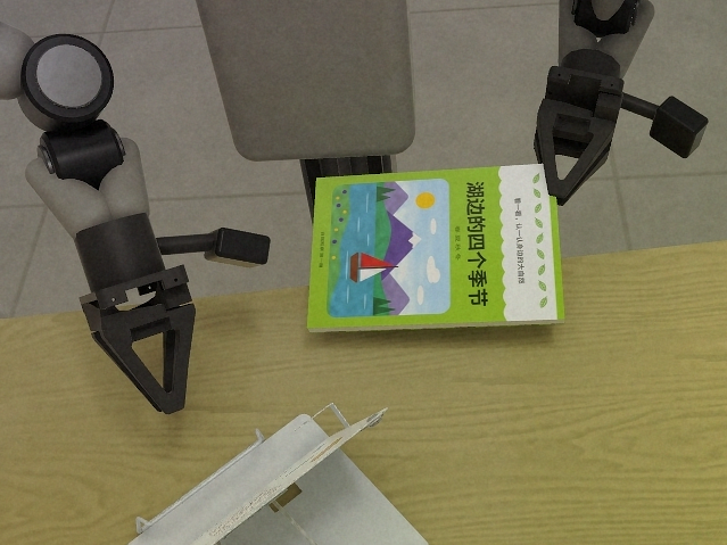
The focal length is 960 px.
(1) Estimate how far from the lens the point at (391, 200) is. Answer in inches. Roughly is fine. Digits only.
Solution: 34
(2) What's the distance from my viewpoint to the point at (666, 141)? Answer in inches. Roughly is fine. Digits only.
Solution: 34
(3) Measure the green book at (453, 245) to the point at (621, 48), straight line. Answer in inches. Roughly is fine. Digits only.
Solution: 10
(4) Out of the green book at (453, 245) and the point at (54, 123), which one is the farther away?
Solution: green book at (453, 245)
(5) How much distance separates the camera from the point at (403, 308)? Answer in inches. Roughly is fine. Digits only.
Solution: 32
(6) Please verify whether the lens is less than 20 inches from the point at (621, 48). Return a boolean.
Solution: False
